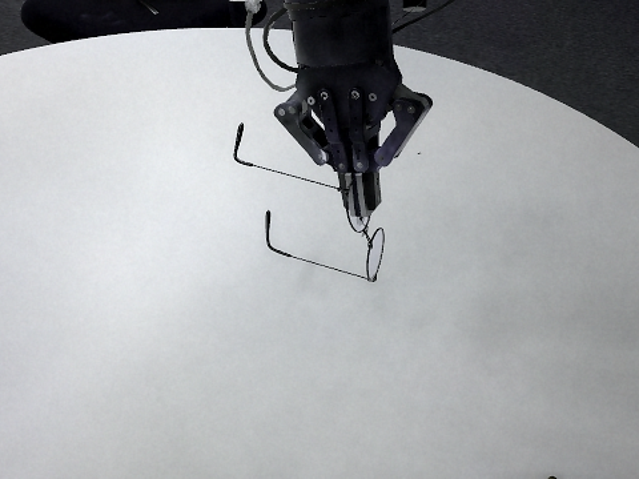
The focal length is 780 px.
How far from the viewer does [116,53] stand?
3.657 feet

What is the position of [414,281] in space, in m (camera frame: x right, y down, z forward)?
(0.092, 0.040, 0.752)

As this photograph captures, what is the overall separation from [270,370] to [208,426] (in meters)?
0.075

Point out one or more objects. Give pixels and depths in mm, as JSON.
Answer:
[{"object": "black wire framed glasses", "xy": [353, 213], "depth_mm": 611}]

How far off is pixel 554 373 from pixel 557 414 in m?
0.043

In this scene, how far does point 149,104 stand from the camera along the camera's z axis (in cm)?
100.8

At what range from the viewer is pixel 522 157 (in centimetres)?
90.6

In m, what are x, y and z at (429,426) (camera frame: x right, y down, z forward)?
(0.088, 0.150, 0.626)

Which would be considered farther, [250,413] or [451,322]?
[451,322]

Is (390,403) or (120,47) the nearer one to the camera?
(390,403)

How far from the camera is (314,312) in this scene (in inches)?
28.48

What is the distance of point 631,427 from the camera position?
2.042ft

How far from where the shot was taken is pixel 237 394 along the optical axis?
0.652 m

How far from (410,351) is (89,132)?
0.511 meters

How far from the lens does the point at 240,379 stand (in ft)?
2.179

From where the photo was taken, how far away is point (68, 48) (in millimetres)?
1129

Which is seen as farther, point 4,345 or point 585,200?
point 585,200

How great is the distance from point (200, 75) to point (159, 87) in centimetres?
6.0
